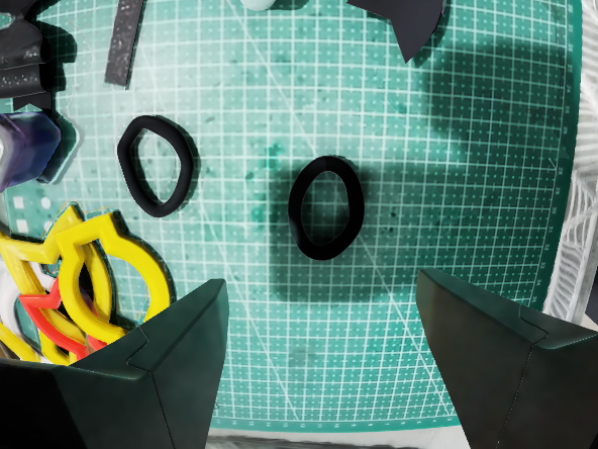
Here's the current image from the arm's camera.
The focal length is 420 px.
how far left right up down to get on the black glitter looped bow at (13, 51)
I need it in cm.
Left: 13.0 cm and up: 7.6 cm
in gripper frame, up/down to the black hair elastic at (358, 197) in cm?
Up: 0.6 cm
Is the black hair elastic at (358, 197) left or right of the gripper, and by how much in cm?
Right: 2.1 cm
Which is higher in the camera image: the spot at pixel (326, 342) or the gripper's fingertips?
The gripper's fingertips
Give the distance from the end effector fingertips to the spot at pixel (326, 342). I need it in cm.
10.6 cm
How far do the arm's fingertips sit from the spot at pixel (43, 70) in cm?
16.2 cm
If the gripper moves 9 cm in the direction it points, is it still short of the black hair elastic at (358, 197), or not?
No
